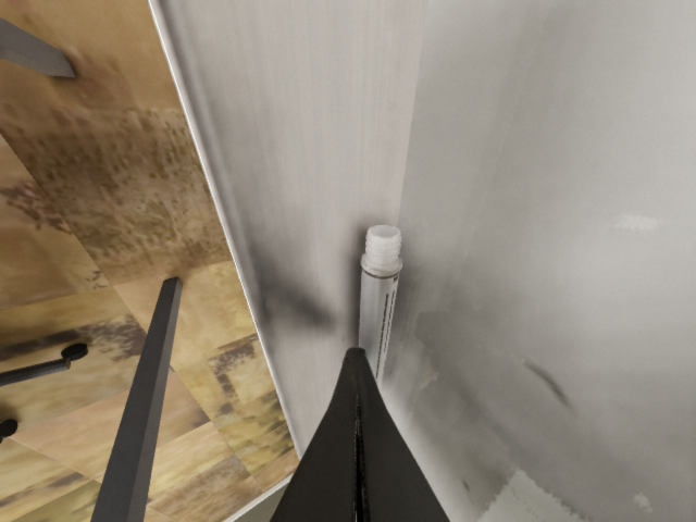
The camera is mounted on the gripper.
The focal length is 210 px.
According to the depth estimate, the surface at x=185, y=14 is 3.7 cm from the camera.
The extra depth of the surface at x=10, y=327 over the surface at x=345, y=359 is 55.3 cm.
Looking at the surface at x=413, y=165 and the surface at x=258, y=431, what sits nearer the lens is the surface at x=413, y=165.
